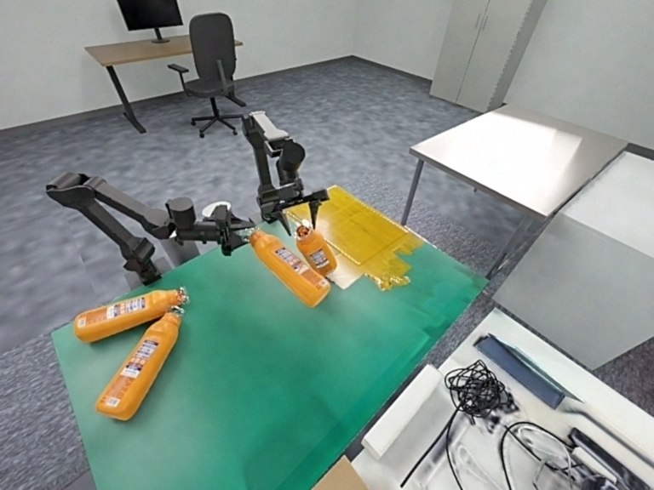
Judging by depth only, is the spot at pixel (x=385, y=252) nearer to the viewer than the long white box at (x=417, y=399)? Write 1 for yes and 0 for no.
0
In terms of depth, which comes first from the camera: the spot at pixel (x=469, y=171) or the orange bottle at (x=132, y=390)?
orange bottle at (x=132, y=390)
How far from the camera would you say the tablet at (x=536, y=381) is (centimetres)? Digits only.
79.7
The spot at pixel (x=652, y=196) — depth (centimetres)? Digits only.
146.3
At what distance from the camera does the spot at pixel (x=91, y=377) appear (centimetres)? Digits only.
78.7
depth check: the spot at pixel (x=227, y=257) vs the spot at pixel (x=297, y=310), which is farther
spot at pixel (x=227, y=257)
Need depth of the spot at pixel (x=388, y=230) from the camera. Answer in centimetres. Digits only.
121.7
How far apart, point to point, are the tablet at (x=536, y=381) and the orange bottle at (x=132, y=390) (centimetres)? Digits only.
105.3
